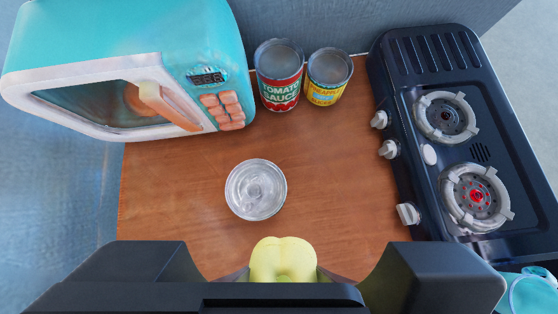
Measured from the camera, the farther of the turquoise cup @ (532, 303) and the turquoise toy microwave @ (60, 75) is the turquoise cup.
Along the camera's viewing axis, the spot at (19, 197) is 261 millimetres out.
The range from the camera to the spot at (244, 256) is 265 millimetres.
